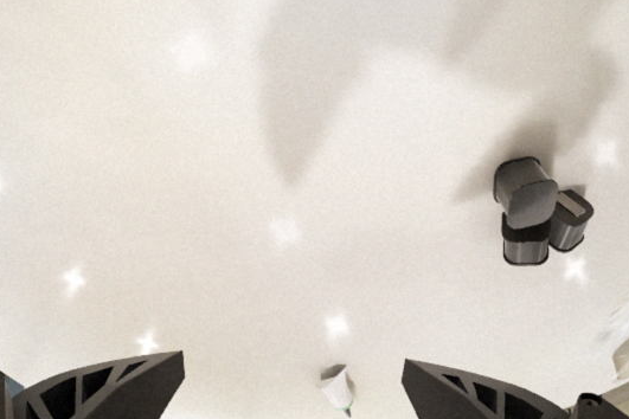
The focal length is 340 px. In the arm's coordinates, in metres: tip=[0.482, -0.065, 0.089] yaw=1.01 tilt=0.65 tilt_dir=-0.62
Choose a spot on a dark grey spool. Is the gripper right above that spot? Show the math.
Dark grey spool: pixel (521, 210)
Where the gripper would land: (304, 224)
Error right in the image ≈ 0.098 m
Error up in the image ≈ 0.037 m
Image right, in the arm's axes = (cos(yaw), sin(yaw)) = (cos(1.01), sin(1.01)) = (0.532, 0.847)
Image up, in the arm's axes = (-sin(yaw), cos(yaw)) = (-0.847, 0.532)
Move = error right × image right + error up × image up = 0.098 × (0.532, 0.847) + 0.037 × (-0.847, 0.532) = (0.021, 0.103) m
New position = tip + move = (0.482, -0.065) + (0.021, 0.103) = (0.503, 0.038) m
Length of the move = √(0.021² + 0.103²) = 0.105 m
Lined up (within 0.02 m)? 0.105 ≥ 0.02, so no
